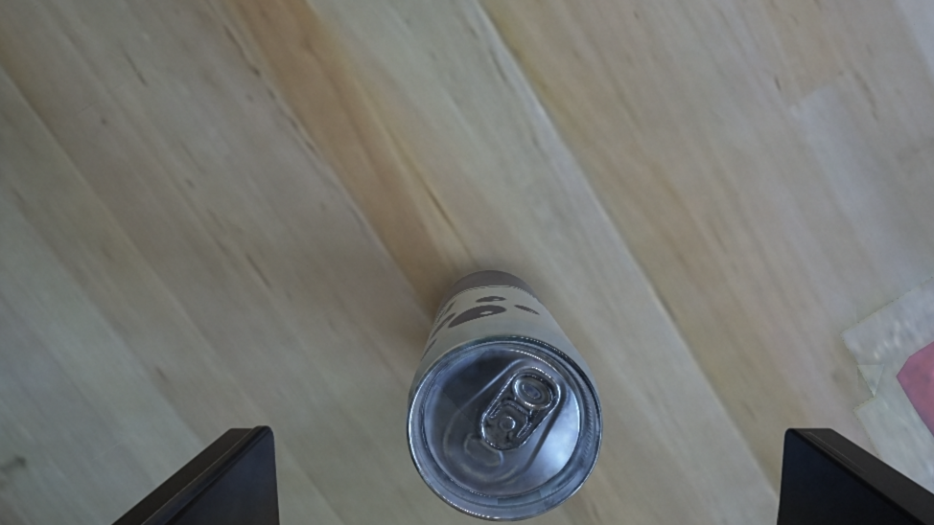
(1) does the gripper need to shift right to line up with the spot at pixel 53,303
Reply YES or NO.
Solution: NO
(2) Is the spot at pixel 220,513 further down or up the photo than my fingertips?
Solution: In the photo, the spot at pixel 220,513 appears further down.
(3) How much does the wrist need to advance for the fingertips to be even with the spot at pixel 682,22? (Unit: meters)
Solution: Approx. 0.168 meters.
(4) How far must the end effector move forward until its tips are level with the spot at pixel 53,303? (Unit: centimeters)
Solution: Around 16.1 centimeters forward.
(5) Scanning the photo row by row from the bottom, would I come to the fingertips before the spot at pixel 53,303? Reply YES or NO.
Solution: YES.
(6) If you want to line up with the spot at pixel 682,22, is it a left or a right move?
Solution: Pretty sure it's right.
